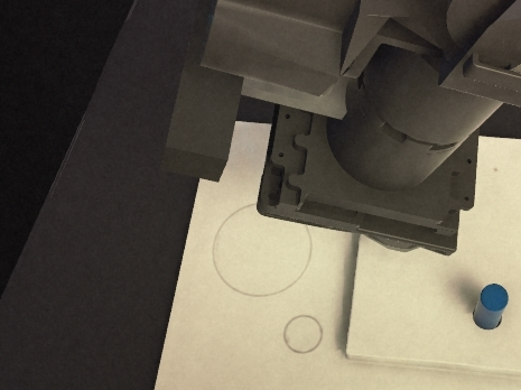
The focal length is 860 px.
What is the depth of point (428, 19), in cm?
28.2
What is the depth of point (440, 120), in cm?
32.7
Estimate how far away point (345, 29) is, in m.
0.29
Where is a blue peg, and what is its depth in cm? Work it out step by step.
Position in the image: (487, 317)
Edges: (478, 300), (502, 312)
Span in pixels = √((502 − 478)² + (312 − 300)²) = 27 px
Physical span ≈ 1.5 cm
Distance from the camera = focal length × physical span / span in pixels = 860 × 1.5 / 27 = 47.8 cm
